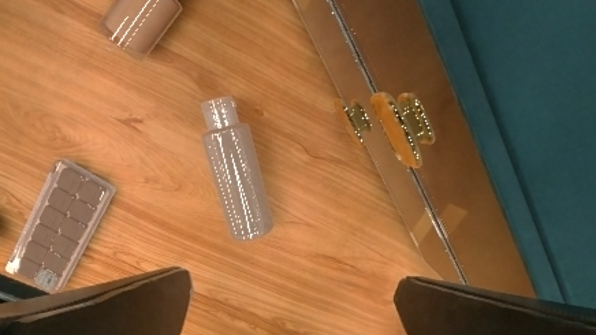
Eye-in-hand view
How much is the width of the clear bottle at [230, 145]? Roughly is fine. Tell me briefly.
The estimated width of the clear bottle at [230, 145] is 4cm.
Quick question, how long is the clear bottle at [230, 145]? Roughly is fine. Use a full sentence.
Measured end to end, the clear bottle at [230, 145] is approximately 9cm.
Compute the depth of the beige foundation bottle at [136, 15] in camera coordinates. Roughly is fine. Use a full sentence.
The z-distance from the camera to the beige foundation bottle at [136, 15] is 21cm.
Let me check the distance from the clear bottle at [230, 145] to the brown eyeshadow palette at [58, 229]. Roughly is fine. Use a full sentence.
A straight line from the clear bottle at [230, 145] to the brown eyeshadow palette at [58, 229] would be 19cm long.
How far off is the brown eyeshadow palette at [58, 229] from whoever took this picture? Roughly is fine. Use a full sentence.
Looking through the camera, the brown eyeshadow palette at [58, 229] is about 28cm away.
